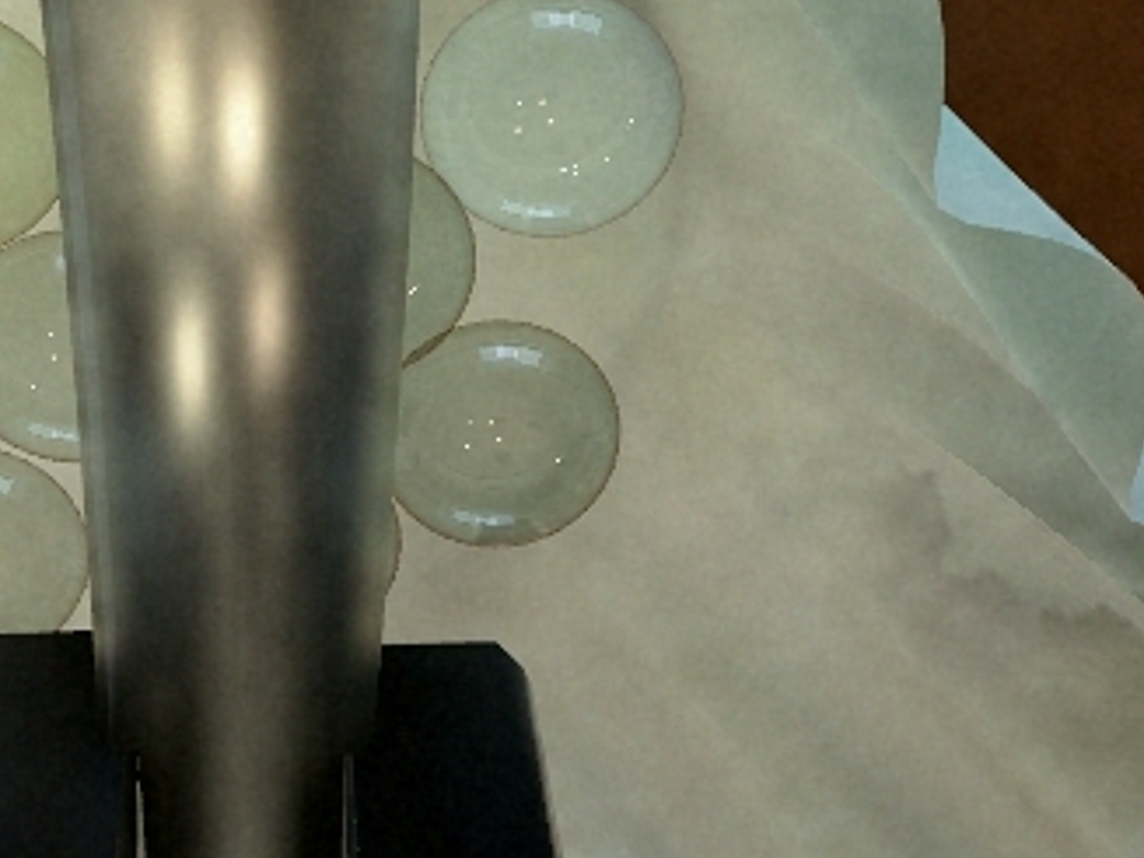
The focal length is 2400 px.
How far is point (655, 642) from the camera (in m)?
0.178
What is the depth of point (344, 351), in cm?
6.9
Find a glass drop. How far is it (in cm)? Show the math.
Pixel: (551, 131)
Edge pixels: (460, 202), (645, 17)
Size in the image = sqrt((645 - 460)^2 + (202 - 17)^2) = 262 px
Actual size: about 1.8 cm
Distance from the camera = focal length * actual size / size in the image = 2400 * 1.8 / 262 = 16.5 cm
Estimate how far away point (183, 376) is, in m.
0.069
